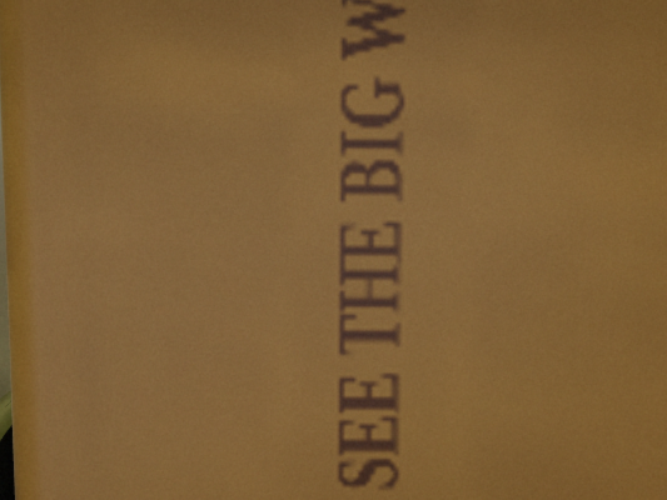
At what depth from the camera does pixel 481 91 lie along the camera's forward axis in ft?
0.253

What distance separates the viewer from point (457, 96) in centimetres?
7.7

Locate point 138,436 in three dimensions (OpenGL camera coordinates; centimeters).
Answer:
(-1.7, -1.6, -8.1)

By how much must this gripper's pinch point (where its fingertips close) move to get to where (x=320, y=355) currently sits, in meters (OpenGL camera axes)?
(-0.005, 0.003, 0.028)

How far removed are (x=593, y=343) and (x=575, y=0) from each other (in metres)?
0.029

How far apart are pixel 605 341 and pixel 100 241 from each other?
0.045 meters

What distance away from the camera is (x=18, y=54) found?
7.7cm

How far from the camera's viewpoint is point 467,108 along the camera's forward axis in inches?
3.05

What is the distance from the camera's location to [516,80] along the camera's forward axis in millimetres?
77

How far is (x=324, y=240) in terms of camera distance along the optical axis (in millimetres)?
79

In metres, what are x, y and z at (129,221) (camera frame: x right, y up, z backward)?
(-0.017, 0.002, -0.078)

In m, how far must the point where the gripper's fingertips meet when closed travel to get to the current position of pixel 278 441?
0.029

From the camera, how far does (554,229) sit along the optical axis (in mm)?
79

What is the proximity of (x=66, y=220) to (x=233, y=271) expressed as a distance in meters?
0.015

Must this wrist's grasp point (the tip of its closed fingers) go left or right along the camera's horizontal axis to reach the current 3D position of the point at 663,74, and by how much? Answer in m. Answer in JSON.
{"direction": "right", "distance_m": 0.024}

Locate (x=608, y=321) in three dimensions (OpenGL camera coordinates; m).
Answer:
(0.024, -0.006, -0.080)

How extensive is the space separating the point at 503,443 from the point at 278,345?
0.022 m

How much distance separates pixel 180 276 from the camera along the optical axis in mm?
79

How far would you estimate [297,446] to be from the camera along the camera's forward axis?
0.265 feet
